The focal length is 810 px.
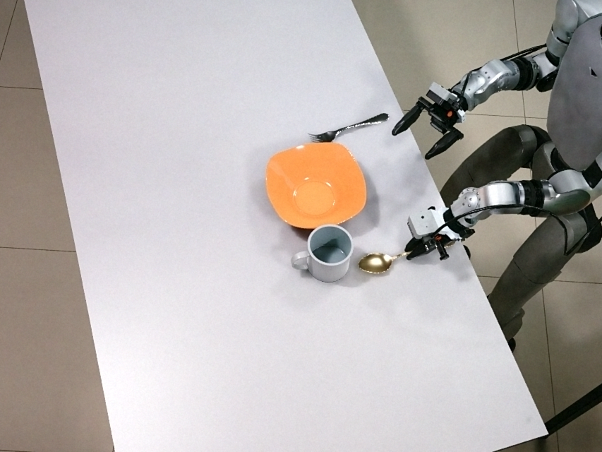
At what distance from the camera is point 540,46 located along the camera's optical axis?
1709 millimetres

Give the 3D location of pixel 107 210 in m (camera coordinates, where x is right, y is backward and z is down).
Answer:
(-0.391, -1.628, -0.032)

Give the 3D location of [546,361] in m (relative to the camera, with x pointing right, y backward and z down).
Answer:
(0.694, -2.299, 0.384)

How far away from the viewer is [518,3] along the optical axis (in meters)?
2.945

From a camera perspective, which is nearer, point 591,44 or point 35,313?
point 591,44

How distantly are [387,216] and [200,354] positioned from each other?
1.537ft

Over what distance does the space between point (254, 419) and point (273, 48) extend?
852mm

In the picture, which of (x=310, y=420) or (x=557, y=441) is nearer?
(x=310, y=420)

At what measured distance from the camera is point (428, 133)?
265.8 centimetres

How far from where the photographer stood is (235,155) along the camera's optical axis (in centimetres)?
170.1

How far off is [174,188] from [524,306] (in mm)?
1203

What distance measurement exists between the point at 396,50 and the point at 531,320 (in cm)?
105.3

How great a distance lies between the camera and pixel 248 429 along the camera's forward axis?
1429 millimetres

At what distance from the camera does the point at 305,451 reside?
1.414 meters

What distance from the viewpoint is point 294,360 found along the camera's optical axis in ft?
4.895

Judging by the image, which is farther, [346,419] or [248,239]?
[248,239]

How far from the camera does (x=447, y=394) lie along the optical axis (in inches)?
57.95
